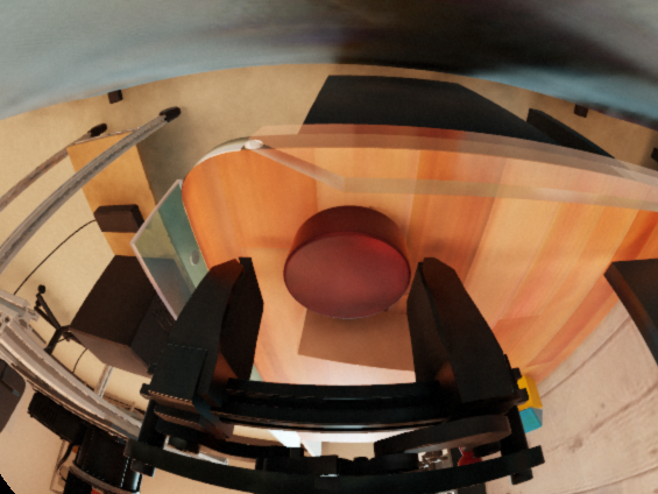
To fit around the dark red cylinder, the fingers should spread 37 millimeters.
